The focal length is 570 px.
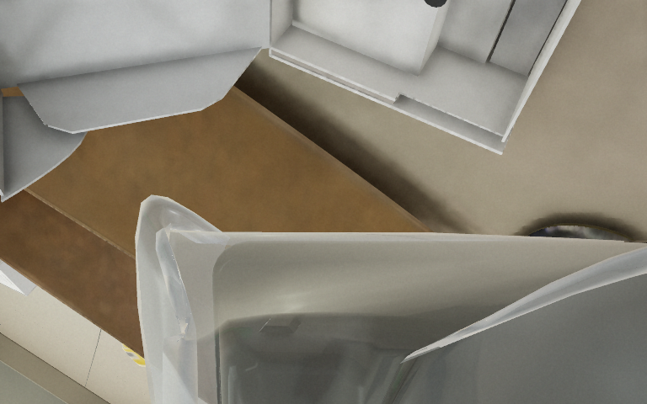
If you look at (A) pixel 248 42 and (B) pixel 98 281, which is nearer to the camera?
(A) pixel 248 42

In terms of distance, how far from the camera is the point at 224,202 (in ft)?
1.393

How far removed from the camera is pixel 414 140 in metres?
0.444

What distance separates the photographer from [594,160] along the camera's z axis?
1.243 ft

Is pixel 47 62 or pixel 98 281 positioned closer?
pixel 47 62

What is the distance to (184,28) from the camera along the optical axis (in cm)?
30.3

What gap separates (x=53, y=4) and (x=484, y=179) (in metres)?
0.314

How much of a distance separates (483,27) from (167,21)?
0.569 feet

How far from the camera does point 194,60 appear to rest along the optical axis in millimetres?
319

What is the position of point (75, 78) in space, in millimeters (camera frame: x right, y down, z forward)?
(-132, -66, 303)

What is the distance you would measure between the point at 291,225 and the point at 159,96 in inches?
6.40

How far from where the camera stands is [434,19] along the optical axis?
0.971 ft

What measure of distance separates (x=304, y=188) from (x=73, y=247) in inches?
14.53

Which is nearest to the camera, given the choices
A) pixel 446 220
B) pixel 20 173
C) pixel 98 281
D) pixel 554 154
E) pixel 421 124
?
pixel 20 173

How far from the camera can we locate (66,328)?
178.2 centimetres

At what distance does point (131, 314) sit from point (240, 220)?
0.312 metres

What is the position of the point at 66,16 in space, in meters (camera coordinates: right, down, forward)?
(-0.124, -0.090, 0.276)

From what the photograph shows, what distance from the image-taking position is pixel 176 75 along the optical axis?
311 millimetres

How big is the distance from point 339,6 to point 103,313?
489 mm

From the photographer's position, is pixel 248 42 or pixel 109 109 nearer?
pixel 109 109

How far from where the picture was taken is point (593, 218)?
0.418m

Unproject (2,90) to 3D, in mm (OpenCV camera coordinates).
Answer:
(-226, -79, 402)

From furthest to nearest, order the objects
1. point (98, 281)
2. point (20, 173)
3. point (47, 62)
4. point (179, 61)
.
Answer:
point (98, 281), point (179, 61), point (47, 62), point (20, 173)
